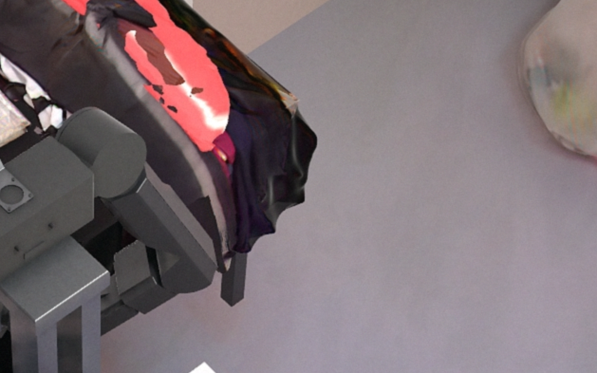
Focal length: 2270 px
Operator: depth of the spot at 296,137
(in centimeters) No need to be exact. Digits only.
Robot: 470
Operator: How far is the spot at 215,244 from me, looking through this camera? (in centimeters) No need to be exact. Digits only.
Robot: 460
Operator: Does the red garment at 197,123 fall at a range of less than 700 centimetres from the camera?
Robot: Yes.
